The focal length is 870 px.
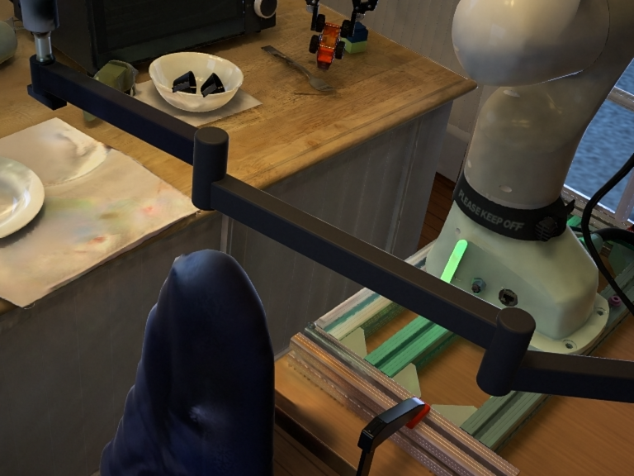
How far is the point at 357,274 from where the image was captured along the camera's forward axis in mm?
576

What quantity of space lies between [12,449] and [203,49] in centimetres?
69.2

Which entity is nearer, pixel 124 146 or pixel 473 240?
pixel 473 240

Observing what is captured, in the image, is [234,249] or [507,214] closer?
[507,214]

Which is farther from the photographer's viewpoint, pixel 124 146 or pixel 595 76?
pixel 124 146

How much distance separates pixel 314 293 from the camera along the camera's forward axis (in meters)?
1.518

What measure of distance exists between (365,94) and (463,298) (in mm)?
881

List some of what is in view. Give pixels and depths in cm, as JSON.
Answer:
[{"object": "silver fork", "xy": [320, 85], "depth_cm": 138.8}, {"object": "dark blue cloth", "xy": [187, 419], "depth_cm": 72.8}, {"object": "toy monster truck", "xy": [327, 54], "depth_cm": 134.1}]

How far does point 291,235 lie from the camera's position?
23.36 inches

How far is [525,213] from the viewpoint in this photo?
3.099 ft

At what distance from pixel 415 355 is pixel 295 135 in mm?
443

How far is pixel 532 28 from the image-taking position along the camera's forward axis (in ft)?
2.545

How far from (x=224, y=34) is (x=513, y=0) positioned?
2.399 feet

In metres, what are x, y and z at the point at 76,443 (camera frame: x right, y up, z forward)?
(-0.338, -0.288, 1.226)

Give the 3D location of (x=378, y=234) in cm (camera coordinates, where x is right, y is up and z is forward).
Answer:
(11.2, 0.7, 158.3)

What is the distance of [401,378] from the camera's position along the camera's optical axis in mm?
922

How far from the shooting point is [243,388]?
0.684 meters

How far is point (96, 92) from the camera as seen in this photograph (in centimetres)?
66.6
